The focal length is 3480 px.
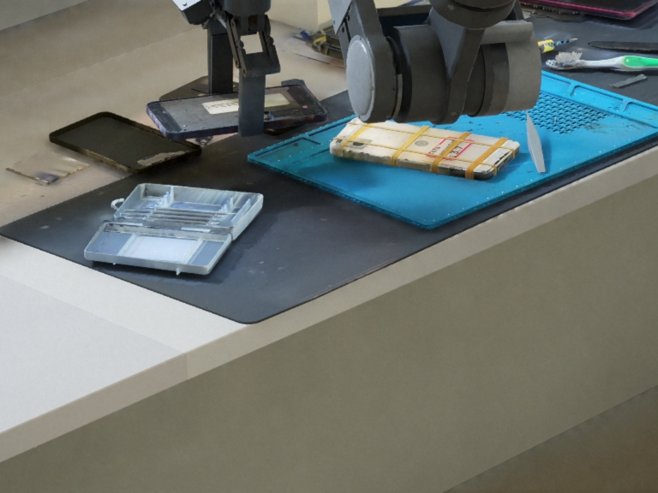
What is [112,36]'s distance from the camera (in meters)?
3.440

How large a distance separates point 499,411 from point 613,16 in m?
0.893

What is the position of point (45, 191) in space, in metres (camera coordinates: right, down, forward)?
(-0.250, -0.049, 3.080)

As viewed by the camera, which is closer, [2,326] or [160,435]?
[2,326]

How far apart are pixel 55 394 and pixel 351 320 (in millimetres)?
1276

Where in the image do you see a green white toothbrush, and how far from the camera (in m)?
(626, 62), 3.283 m

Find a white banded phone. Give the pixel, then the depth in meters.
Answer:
[411, 155], 3.084 meters

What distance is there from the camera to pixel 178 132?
3.018 metres

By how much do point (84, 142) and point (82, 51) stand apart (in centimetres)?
24.8

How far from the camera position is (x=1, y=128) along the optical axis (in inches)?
126.86

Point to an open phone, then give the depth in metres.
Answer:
[171, 117], 3.044 metres

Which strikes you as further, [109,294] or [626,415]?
[626,415]

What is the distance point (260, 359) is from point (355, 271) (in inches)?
38.75

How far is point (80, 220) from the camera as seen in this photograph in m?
3.011

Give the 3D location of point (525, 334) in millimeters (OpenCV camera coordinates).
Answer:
(236, 106, 4183)

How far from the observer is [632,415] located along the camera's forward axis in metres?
4.324

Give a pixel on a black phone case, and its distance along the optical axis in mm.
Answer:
[94,139], 3180 mm

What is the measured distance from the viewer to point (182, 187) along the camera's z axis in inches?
119.34

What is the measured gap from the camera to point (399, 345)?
13.205 feet

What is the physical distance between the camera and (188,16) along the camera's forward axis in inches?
117.89

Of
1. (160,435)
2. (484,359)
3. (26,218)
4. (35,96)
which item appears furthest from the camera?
(484,359)
